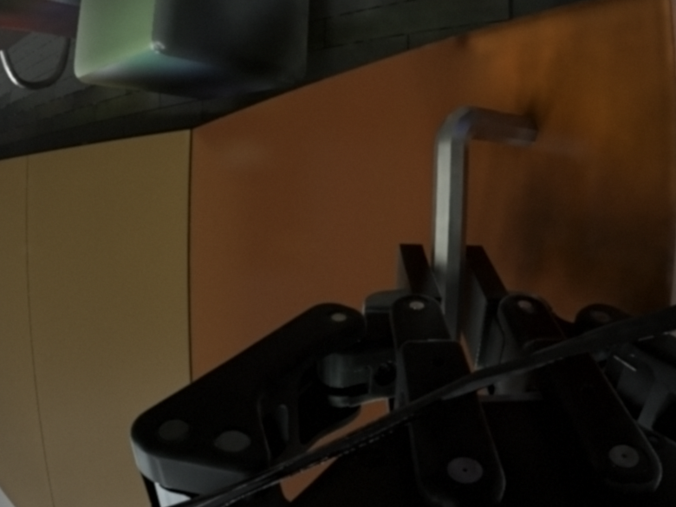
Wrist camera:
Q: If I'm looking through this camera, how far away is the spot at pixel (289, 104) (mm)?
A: Roughly 322 mm.
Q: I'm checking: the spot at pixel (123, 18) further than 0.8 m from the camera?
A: No.
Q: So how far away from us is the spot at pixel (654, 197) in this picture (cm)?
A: Roughly 13.2 cm.
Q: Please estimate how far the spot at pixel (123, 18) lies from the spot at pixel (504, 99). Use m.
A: Roughly 0.608 m.
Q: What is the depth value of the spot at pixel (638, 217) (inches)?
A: Roughly 5.4 in.
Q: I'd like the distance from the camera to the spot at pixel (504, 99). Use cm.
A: Roughly 17.8 cm.
